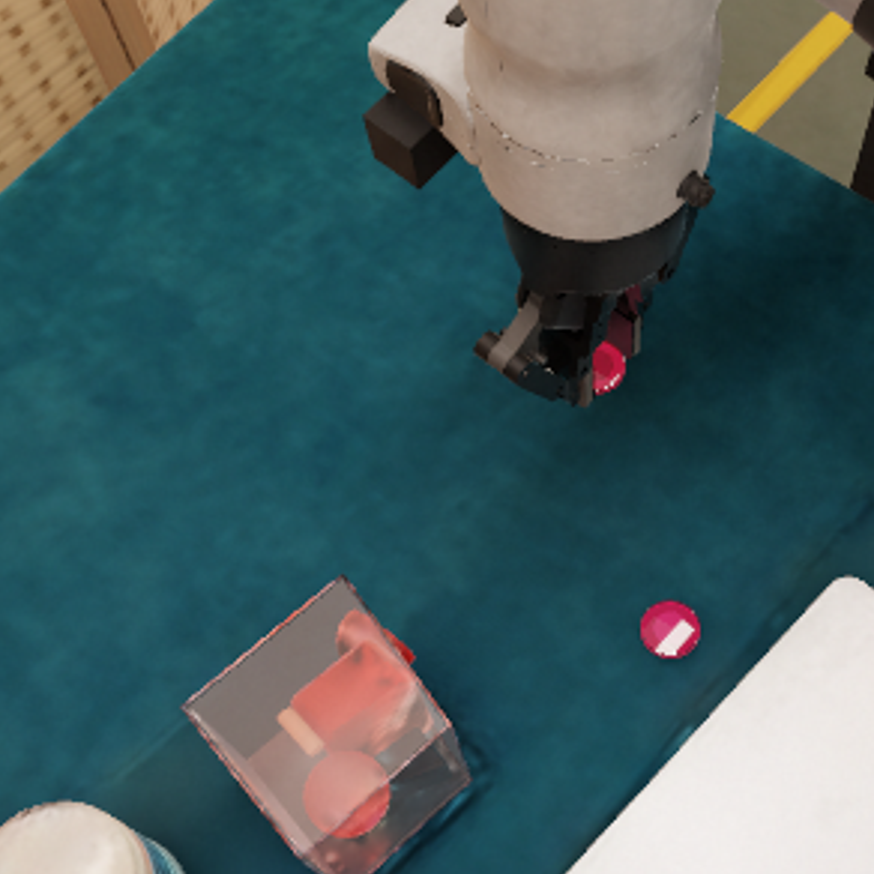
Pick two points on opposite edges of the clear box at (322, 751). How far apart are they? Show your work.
True size: about 8.1 cm
Edges: (257, 806), (415, 675)
Apparent size = sqrt((415 - 257)^2 + (806 - 675)^2) = 205 px
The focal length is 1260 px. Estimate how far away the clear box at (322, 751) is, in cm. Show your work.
Distance from the camera = focal length * true size / apparent size = 1260 * 8.1 / 205 = 49.8 cm
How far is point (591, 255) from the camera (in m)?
0.48
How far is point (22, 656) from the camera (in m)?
0.64
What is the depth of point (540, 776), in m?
0.61
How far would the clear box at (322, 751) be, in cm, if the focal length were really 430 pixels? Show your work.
Distance from the camera = focal length * true size / apparent size = 430 * 8.1 / 205 = 17.0 cm
